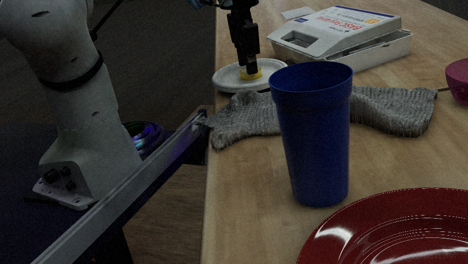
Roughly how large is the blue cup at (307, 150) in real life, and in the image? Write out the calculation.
Actual span ≈ 16.4 cm
Opposite edges: (306, 205), (311, 61)
Apparent span = √((311 − 306)² + (205 − 61)²) = 144 px
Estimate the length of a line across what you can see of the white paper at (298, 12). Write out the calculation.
Actual span ≈ 9.6 cm
Opposite edges: (283, 16), (312, 9)
Apparent span = √((312 − 283)² + (16 − 9)²) = 30 px
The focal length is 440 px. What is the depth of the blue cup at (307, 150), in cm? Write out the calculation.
Distance from the camera = focal length × actual span ÷ apparent span = 440 × 16.4 ÷ 144 = 50.1 cm
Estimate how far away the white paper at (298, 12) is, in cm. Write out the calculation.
Distance from the camera = focal length × actual span ÷ apparent span = 440 × 9.6 ÷ 30 = 140.8 cm
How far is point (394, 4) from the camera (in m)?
1.252
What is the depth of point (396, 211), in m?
0.444
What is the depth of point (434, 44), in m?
0.910
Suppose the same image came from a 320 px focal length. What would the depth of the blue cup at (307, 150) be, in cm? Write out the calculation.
Distance from the camera = focal length × actual span ÷ apparent span = 320 × 16.4 ÷ 144 = 36.4 cm
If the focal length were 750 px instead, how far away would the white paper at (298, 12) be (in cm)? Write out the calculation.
Distance from the camera = focal length × actual span ÷ apparent span = 750 × 9.6 ÷ 30 = 240.0 cm
